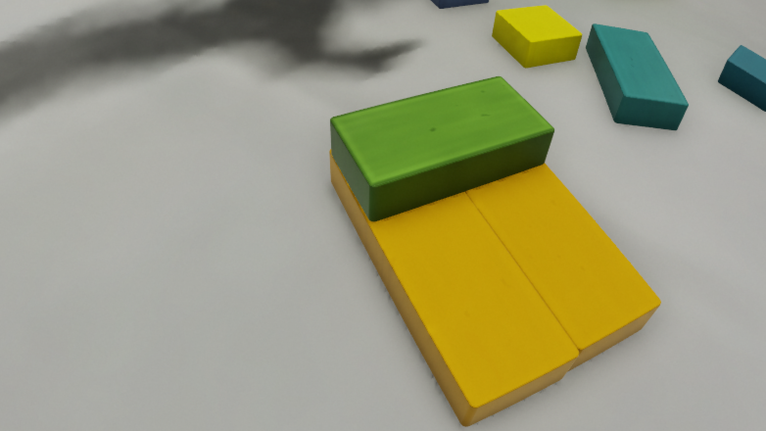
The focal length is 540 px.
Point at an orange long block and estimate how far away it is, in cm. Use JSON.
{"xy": [470, 330], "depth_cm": 12.2}
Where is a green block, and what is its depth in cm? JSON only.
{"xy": [408, 147], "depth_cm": 14.5}
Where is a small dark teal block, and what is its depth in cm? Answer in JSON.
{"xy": [751, 80], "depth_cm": 22.5}
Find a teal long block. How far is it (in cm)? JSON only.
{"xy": [631, 79], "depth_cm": 20.6}
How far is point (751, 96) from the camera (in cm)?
22.9
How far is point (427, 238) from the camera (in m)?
0.141
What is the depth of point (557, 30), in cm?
23.0
